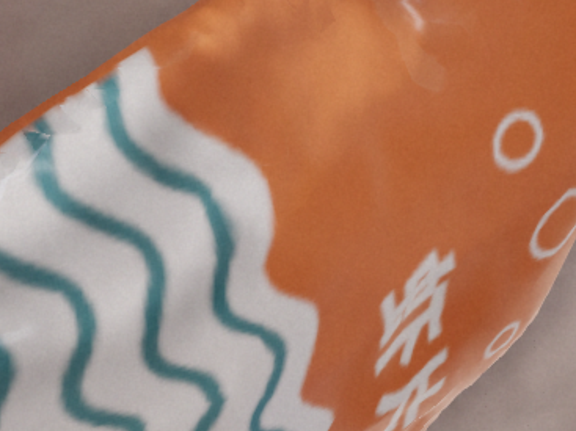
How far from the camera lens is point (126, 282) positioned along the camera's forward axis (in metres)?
0.089

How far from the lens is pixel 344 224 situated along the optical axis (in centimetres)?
10.3

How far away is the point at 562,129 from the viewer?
0.121 m

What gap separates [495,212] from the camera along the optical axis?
0.121 metres

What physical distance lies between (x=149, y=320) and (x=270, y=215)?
1.4cm

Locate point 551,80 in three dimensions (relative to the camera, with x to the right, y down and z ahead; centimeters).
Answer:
(2.9, -1.5, 11.7)

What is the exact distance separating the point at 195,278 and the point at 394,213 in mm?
25

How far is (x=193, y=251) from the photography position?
0.302 ft

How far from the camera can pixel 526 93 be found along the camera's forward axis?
0.116m

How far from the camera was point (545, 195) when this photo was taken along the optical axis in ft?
0.407

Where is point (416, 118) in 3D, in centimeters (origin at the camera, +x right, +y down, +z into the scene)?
(1.3, -1.0, 10.9)

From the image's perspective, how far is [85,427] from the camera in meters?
0.092

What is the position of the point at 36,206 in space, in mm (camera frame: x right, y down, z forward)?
(-19, -1, 85)

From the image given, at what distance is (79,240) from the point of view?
0.283 ft
